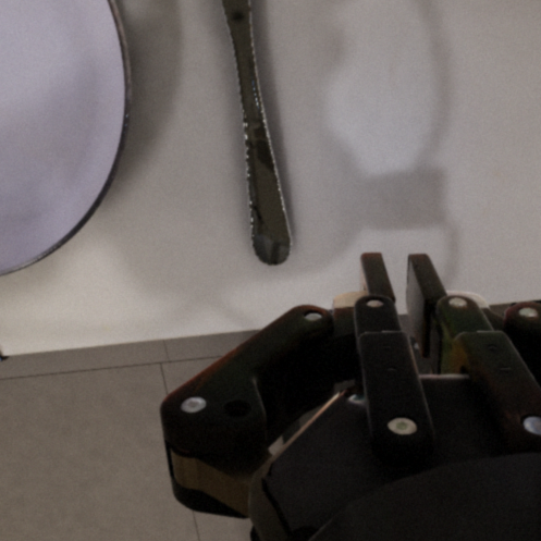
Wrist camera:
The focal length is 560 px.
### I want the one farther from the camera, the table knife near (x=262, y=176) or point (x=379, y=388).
The table knife near (x=262, y=176)

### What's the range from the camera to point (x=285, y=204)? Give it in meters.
Approximately 0.279 meters

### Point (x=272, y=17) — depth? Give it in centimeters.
Approximately 25.1 centimeters

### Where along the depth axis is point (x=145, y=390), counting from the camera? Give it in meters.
Approximately 0.945 meters

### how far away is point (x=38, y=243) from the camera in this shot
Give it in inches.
Approximately 10.2 inches

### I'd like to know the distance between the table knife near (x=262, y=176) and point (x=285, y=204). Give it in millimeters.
Approximately 21 millimeters

